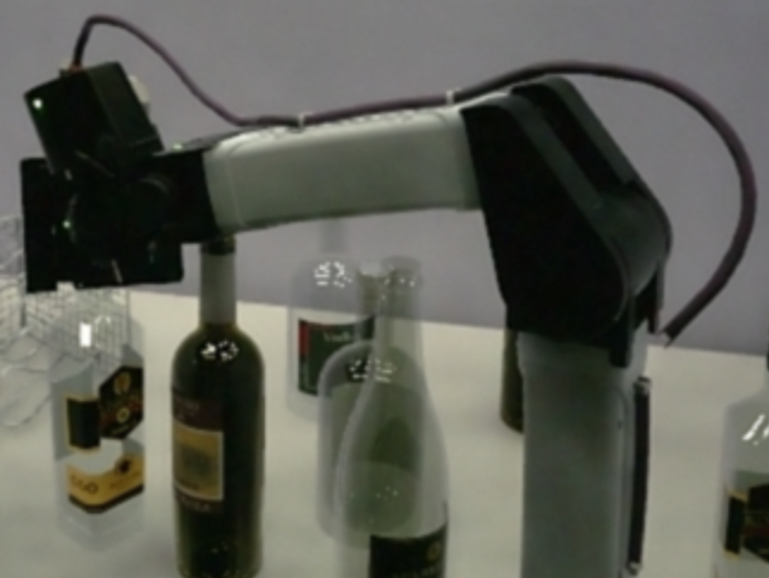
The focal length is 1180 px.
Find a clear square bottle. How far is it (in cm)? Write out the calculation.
Location: (108, 462)
Opposite edges: (50, 423), (145, 418)
Apparent span = √((145 - 50)² + (423 - 418)²) = 95 px
Real span ≈ 8.0 cm
Distance from the camera = focal length × real span / apparent span = 1180 × 8.0 / 95 = 99.4 cm
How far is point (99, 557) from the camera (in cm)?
99.4
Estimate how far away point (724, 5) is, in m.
1.300
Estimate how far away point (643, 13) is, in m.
1.323
